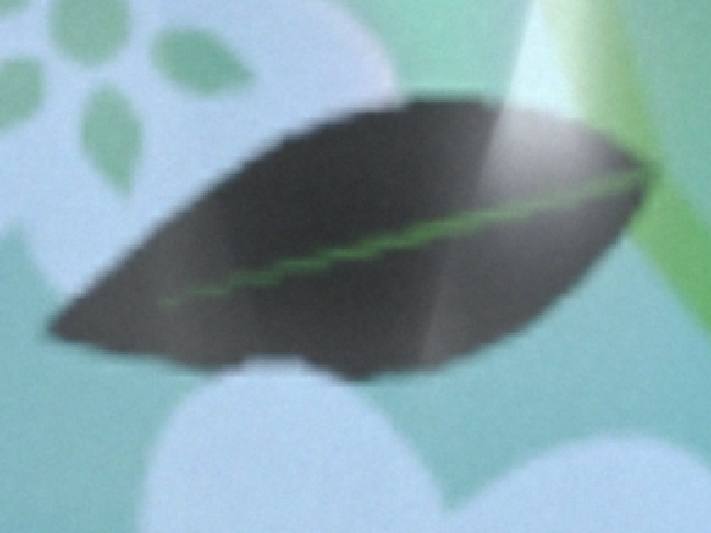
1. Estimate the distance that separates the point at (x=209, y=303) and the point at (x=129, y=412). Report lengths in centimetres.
0.7
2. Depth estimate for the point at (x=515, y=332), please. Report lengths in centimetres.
7.4
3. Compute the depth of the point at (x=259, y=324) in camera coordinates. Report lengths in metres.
0.073
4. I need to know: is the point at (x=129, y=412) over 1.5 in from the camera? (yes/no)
yes
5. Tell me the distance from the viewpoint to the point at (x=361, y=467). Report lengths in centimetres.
7.4
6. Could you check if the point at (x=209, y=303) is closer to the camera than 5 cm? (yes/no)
no
